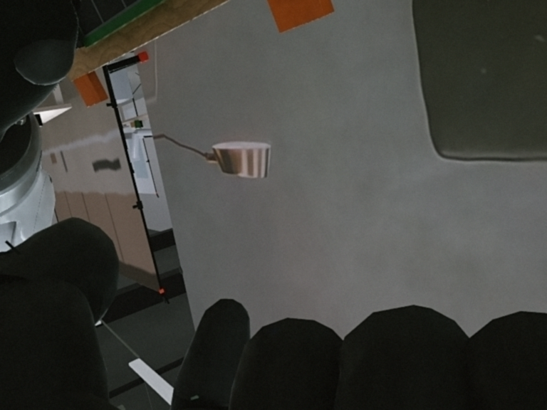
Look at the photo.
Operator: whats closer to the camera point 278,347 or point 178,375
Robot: point 278,347
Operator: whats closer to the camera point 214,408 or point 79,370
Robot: point 79,370
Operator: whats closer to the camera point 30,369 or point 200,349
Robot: point 30,369
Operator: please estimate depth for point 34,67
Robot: about 18.7 centimetres
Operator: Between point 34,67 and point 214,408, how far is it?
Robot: about 14.0 centimetres
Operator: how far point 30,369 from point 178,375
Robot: about 8.5 centimetres
